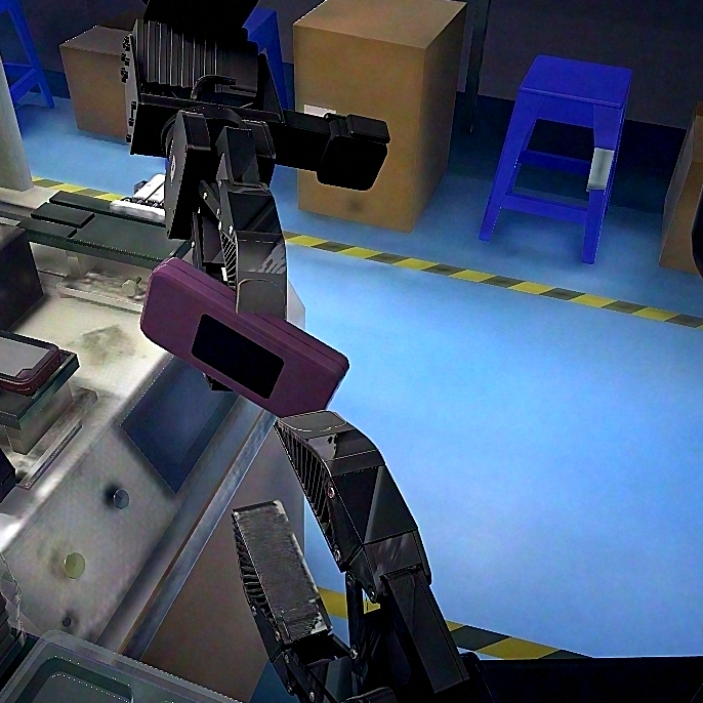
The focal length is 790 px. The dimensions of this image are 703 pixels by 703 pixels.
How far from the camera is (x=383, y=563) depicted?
285 mm

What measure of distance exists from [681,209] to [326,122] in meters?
1.833

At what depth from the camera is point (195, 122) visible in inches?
18.12

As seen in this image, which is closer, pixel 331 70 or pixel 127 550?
pixel 127 550

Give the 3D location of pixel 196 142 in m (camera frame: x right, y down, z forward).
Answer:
(-0.088, -0.118, 0.448)

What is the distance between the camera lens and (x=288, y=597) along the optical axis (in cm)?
36.7

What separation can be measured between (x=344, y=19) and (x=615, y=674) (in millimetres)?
1741

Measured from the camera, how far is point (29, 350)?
2.225 ft

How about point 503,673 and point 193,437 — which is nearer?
point 193,437

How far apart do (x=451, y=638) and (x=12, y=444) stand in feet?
1.665

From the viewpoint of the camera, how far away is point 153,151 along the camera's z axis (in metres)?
0.516

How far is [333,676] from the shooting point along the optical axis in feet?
1.105

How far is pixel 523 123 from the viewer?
2100 millimetres

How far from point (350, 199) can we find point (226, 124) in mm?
1867

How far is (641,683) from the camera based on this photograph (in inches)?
40.39

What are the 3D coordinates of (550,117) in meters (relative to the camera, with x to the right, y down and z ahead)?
(0.517, -0.608, 2.067)

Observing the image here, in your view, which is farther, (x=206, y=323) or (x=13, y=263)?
(x=13, y=263)

